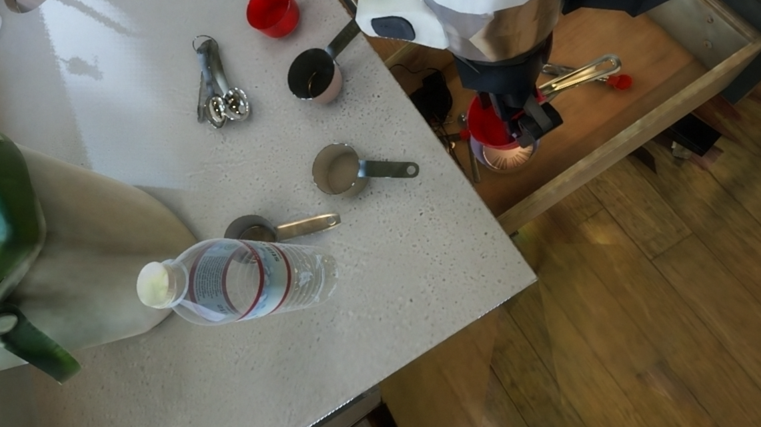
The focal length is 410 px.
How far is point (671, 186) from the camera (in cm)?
115.1
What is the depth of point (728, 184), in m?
1.107
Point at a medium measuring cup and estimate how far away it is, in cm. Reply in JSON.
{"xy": [307, 70], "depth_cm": 48.0}
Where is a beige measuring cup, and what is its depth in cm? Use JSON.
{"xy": [333, 172], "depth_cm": 45.3}
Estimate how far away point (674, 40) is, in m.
0.506
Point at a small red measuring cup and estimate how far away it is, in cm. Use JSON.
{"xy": [273, 11], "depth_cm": 52.6}
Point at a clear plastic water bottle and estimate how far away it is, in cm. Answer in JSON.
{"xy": [249, 272], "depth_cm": 28.7}
